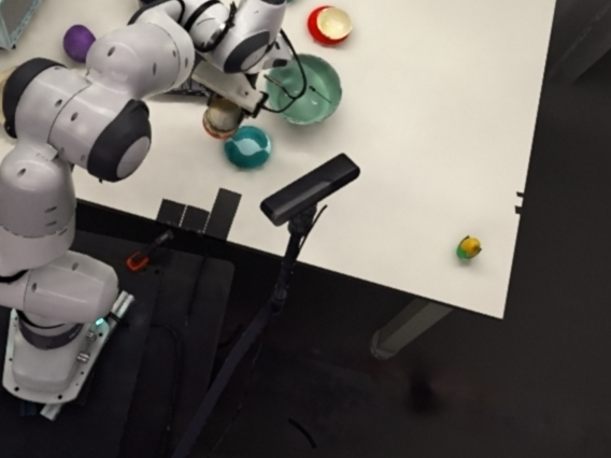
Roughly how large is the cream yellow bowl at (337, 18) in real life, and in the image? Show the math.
Physical size ≈ 8.0 cm
Edges: (317, 23), (351, 23)
Size in the image = 351 − 317 = 34 px
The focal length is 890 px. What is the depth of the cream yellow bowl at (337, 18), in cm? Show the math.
Depth = focal length × physical size ÷ size in the image = 890 × 8.0 ÷ 34 = 209.4 cm
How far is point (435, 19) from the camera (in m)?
2.17
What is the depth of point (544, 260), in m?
2.83
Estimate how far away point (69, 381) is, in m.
1.66
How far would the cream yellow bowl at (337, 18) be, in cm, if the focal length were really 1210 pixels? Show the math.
Depth = focal length × physical size ÷ size in the image = 1210 × 8.0 ÷ 34 = 284.7 cm
